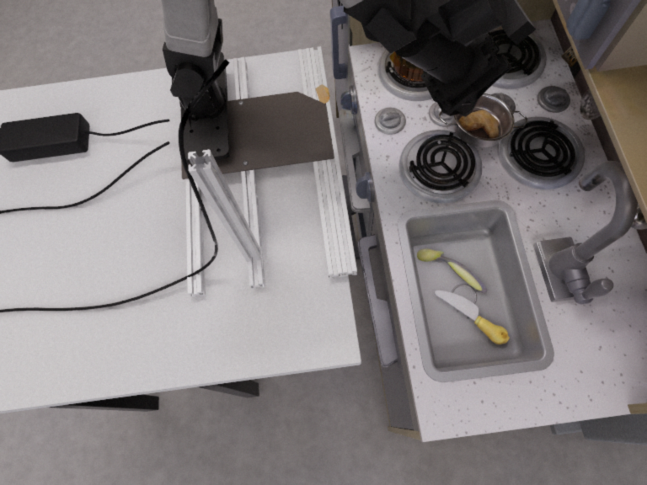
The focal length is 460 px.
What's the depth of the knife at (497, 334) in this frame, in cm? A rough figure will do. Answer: 70
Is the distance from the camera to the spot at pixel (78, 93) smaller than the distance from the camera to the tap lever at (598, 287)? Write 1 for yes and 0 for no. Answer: 0
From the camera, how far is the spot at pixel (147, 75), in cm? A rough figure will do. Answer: 79
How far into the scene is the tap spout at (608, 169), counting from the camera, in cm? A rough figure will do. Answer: 54
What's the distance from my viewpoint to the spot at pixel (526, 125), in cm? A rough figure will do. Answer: 76
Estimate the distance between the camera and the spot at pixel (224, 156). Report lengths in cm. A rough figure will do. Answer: 68
